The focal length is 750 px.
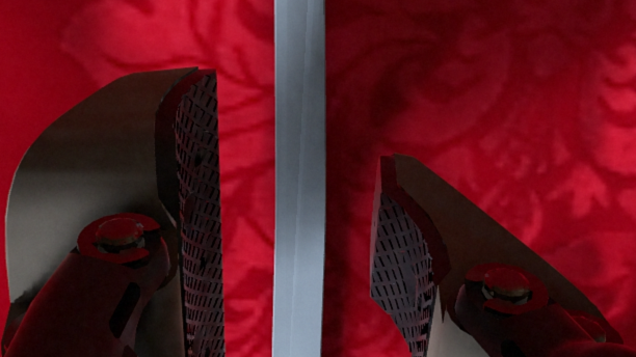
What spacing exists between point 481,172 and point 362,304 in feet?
0.12

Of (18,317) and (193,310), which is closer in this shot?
(18,317)

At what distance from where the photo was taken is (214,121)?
106 millimetres

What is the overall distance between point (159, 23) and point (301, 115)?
0.103ft

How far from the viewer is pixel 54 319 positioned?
0.07 m

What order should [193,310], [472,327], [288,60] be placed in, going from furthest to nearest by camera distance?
[288,60], [193,310], [472,327]

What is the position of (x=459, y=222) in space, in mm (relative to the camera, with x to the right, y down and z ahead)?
(20, 6, 108)

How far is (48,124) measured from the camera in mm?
137

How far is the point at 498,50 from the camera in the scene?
0.14 m

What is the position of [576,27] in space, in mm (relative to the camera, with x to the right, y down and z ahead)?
(47, -28, 140)

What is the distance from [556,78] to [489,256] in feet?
0.18

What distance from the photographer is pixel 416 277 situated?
0.11 meters

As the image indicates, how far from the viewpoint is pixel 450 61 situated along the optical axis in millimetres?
141

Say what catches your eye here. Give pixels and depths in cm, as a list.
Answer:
- light grey tweezers (309,84): 13.4 cm

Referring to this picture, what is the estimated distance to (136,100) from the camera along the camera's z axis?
0.09 meters

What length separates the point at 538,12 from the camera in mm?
139

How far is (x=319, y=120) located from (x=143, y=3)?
39 millimetres

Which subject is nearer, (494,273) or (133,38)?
(494,273)
